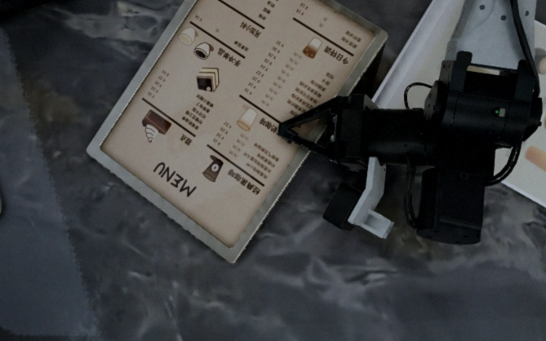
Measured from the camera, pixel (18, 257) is 62 centimeters away.
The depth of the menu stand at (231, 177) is 61 centimeters.
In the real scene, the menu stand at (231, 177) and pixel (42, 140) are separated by 24 centimeters, point to point.
